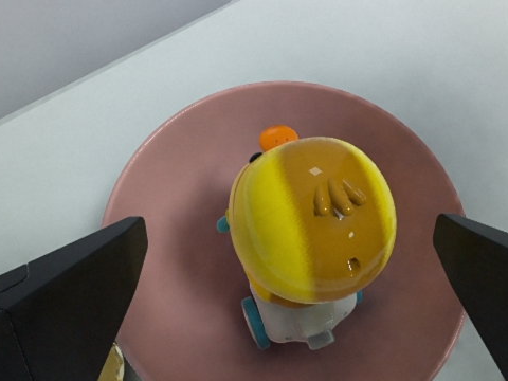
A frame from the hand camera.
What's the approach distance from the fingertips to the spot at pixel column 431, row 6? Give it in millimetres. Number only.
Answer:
239
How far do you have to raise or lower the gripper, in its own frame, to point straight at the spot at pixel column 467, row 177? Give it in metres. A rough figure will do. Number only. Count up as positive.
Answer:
-0.03
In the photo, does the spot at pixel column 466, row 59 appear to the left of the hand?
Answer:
No
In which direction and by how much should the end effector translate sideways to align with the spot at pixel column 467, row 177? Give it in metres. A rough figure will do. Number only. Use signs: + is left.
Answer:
-0.13
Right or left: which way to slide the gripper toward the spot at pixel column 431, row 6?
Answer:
right
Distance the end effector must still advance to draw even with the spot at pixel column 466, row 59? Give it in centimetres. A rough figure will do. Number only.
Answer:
20
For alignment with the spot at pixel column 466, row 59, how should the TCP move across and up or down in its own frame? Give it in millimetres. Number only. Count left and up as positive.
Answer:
[-148, 35]
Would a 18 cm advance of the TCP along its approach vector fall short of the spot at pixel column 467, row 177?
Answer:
No
